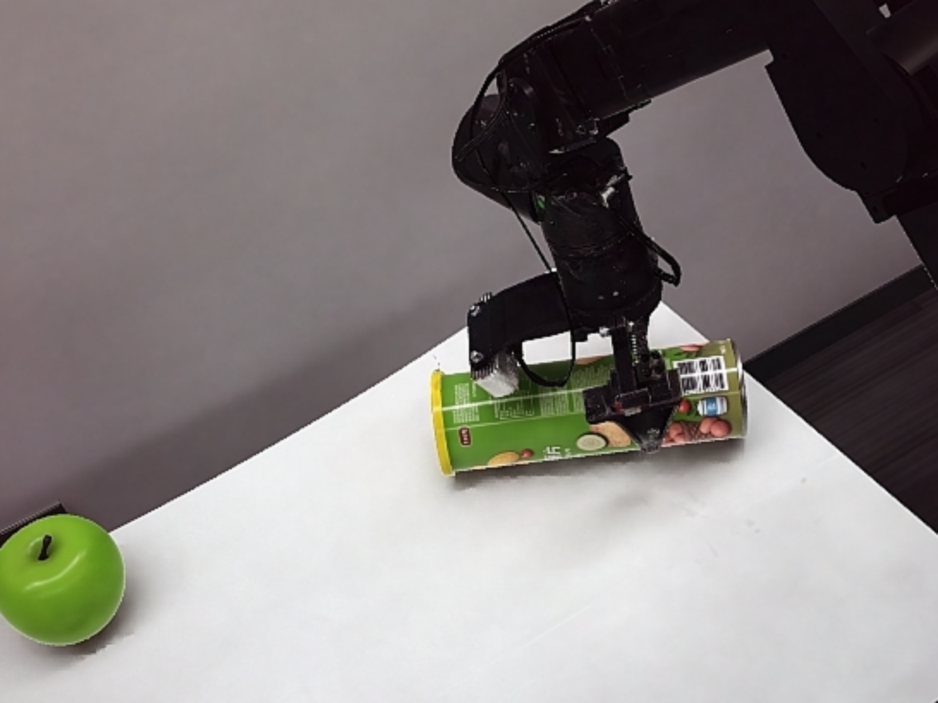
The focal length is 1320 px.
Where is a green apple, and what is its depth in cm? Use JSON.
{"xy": [83, 561], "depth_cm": 82.1}
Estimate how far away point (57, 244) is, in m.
1.149
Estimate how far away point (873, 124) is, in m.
0.496
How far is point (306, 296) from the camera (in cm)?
133.1
